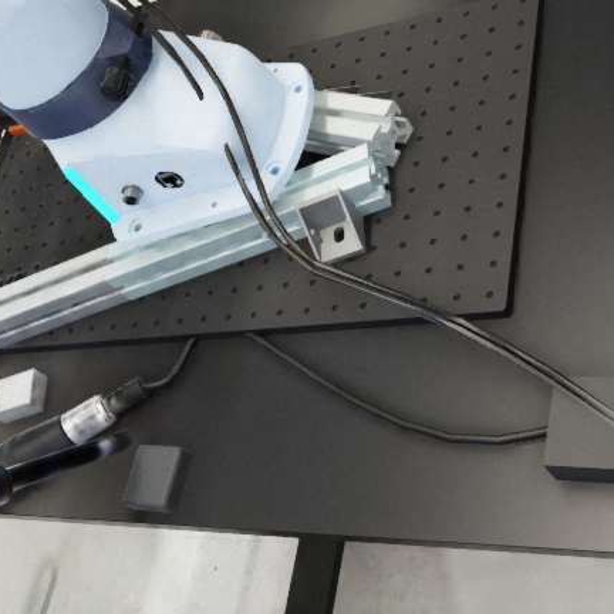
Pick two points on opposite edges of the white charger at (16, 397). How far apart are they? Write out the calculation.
Real size ≈ 4.0 cm
Opposite edges: (10, 376), (23, 417)
Size in pixels = √((23 - 10)² + (417 - 376)²) = 43 px
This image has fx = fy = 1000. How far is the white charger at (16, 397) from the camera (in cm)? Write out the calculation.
Depth = focal length · real size / size in pixels = 1000 · 4.0 / 43 = 93.0 cm
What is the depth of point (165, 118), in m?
0.75
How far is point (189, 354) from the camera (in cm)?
84.4
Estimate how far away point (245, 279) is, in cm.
83.9
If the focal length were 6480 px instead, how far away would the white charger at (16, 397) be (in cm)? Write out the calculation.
Depth = focal length · real size / size in pixels = 6480 · 4.0 / 43 = 602.8 cm
